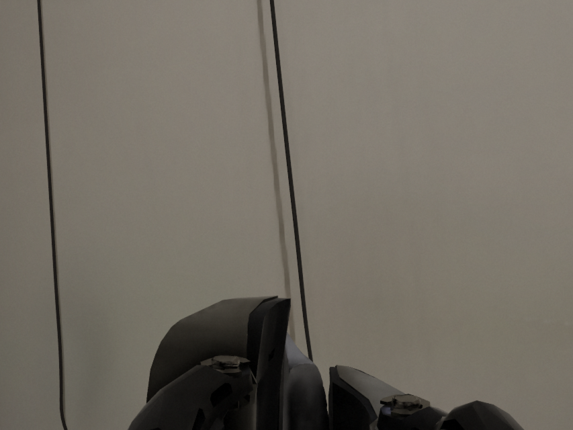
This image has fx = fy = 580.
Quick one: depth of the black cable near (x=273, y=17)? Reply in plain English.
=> The camera sees the black cable near (x=273, y=17) at a depth of 46.4 cm.
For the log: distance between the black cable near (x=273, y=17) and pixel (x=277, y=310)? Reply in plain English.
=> Pixel (x=277, y=310) lies at a distance from the black cable near (x=273, y=17) of about 38.5 cm.
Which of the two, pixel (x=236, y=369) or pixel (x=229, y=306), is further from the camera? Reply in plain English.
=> Given pixel (x=236, y=369) and pixel (x=229, y=306), the farther one from the lens is pixel (x=229, y=306).
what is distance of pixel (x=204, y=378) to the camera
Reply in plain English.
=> Seen from the camera, pixel (x=204, y=378) lies at a depth of 9.0 cm.
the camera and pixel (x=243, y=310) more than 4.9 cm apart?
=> yes
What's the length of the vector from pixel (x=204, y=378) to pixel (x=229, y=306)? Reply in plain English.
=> The estimated distance from pixel (x=229, y=306) to pixel (x=204, y=378) is 3.0 cm.
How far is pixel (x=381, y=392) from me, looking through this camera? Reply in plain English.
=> The depth of pixel (x=381, y=392) is 12.3 cm.
